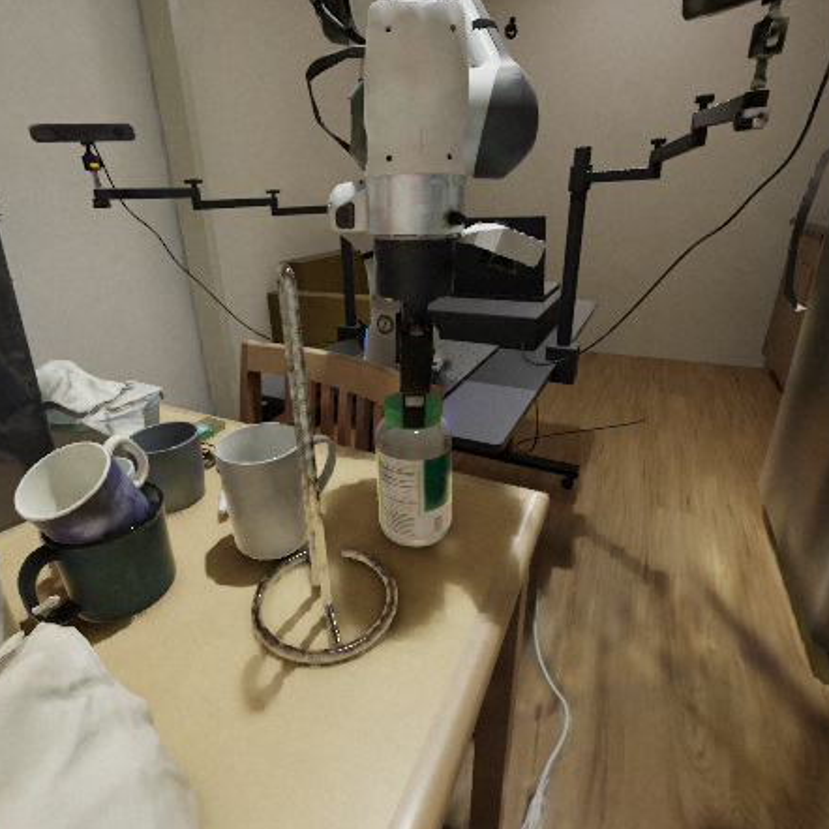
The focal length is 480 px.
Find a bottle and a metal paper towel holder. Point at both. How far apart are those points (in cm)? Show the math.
Bottle: pixel (406, 512), depth ~ 49.4 cm
Metal paper towel holder: pixel (317, 535), depth ~ 40.1 cm
Difference in the image plane ~ 8.1 cm
Depth difference = 49.4 - 40.1 = 9.3 cm
Total distance = sqrt(difference in the image plane**2 + depth difference**2) = sqrt(8.1**2 + 9.3**2) = 12.3 cm
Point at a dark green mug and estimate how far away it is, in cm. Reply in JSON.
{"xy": [128, 580], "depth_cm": 43.1}
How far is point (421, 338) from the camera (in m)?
0.40
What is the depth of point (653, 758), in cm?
101.0
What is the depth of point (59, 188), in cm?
176.4
